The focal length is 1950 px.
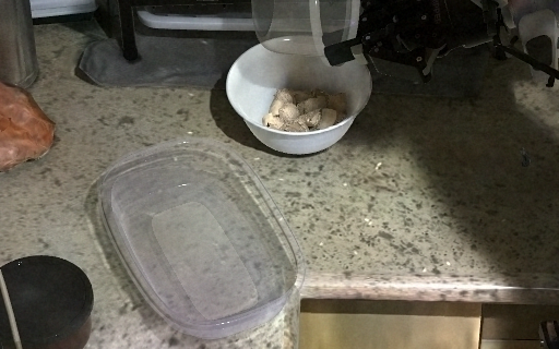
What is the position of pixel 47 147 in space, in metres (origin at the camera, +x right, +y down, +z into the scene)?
(-0.237, -0.027, 1.989)

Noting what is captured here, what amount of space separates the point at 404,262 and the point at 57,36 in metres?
0.497

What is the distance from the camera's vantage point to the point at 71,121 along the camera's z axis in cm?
203.2

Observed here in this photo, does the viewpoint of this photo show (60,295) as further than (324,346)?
No

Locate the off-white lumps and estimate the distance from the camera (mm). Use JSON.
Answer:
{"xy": [286, 97], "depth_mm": 2015}

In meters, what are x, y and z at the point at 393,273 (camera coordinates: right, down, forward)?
(0.110, 0.095, 1.875)

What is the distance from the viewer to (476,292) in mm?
1865

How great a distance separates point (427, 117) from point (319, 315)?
24.8 centimetres

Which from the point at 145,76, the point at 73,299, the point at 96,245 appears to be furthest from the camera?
the point at 145,76

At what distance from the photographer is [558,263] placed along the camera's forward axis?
188.0 cm

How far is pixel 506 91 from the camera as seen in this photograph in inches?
80.83

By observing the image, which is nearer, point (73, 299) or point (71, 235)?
point (73, 299)

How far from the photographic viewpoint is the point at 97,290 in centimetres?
186.6

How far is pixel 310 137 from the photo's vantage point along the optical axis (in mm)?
1934

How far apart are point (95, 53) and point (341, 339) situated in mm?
411

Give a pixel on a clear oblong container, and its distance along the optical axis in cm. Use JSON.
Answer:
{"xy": [221, 226], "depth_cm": 191.9}

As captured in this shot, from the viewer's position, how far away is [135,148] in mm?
2002

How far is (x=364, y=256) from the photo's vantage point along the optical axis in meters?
1.891

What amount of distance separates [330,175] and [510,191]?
0.597 ft
